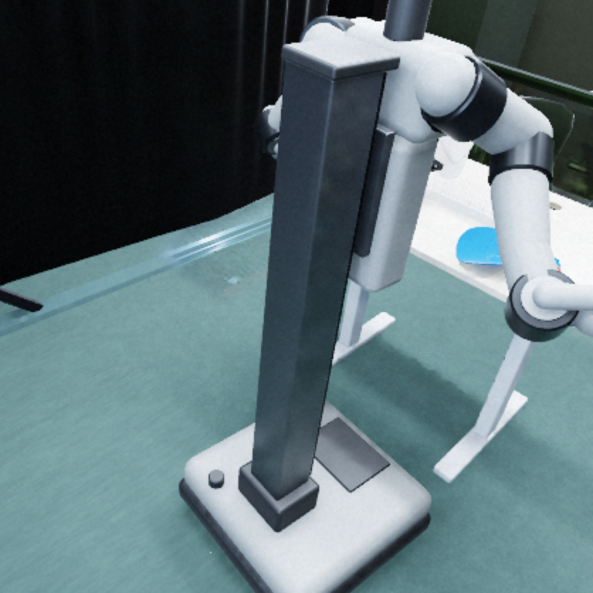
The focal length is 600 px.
From where this photo was taken, how far away is point [358, 318]?
Answer: 211.3 centimeters
Which is closer to where the photo was taken from, point [341, 100] or point [267, 515]?
Answer: point [341, 100]
What depth does the camera see point [369, 172] at?
Answer: 94.8 centimeters
I want to know how far point [341, 100] is from point [274, 275].
Answer: 33.4 centimeters
Checking: how far is point [274, 275] from my camera right now?
Answer: 103.4 centimeters
How far from the camera would you say point [312, 491] is?
Answer: 136.7 centimeters
Checking: how far is point [356, 241] from my camera right now?
Answer: 102.2 centimeters
